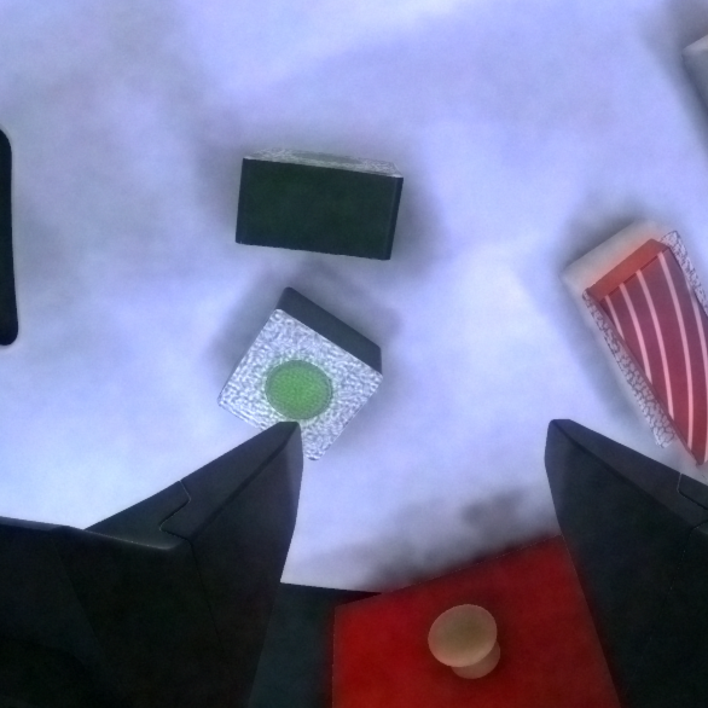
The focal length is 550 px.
Question: Tell me which of the red striped sushi topping seen at (694,377) and the point at (112,341) is more distant from the lens. Reply in plain English.
Answer: That's the point at (112,341).

Question: Which has the larger distance to the camera, the point at (216,651) or the rice seen at (703,61)? Reply in plain English.
Answer: I think the rice seen at (703,61).

Question: Give me the direct distance from the red striped sushi topping seen at (694,377) to the rice seen at (703,61). Reply in plain English.
Answer: 97 mm

Question: Quick one: depth of the point at (398,497)? Reply in plain English.
Answer: Estimated at 201 mm.

